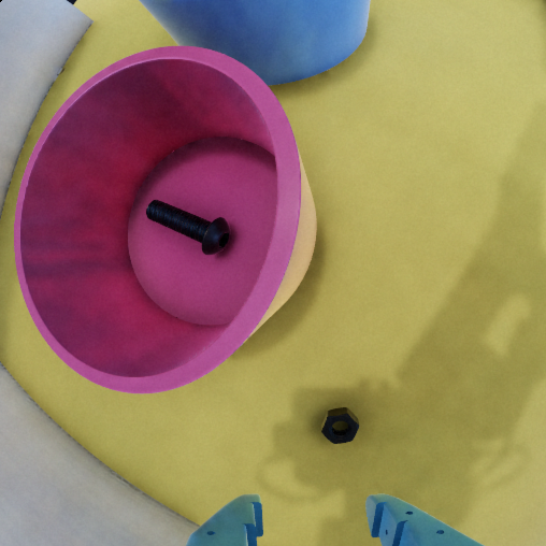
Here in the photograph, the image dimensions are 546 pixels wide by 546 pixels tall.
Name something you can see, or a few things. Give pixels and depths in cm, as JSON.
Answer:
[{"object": "round pink container", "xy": [181, 126], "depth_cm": 9.4}, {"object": "black bolt", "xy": [201, 233], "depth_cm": 9.8}, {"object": "black nut", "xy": [343, 435], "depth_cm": 10.2}]

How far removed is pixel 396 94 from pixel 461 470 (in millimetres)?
165

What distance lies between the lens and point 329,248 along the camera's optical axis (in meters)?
0.106

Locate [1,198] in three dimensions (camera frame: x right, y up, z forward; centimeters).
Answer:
(-17.4, 5.8, 13.7)

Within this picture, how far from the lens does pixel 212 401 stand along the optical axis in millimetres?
117

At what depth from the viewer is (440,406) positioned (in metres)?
0.099

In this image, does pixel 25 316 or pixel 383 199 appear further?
pixel 25 316

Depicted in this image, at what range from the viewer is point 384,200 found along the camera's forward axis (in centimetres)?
10.1

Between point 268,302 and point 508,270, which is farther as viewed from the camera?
point 508,270

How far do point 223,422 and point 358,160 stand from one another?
119 millimetres

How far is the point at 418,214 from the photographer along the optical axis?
0.099 meters

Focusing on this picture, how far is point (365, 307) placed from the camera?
10.4 centimetres

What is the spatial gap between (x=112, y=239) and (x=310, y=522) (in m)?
0.160

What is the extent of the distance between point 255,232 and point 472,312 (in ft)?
0.283

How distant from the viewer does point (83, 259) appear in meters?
0.089

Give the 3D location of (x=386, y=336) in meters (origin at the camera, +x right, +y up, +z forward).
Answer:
(0.042, -0.023, 0.103)

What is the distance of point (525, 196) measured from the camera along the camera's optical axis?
8.9 centimetres

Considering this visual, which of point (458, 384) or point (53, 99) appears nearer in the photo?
point (458, 384)
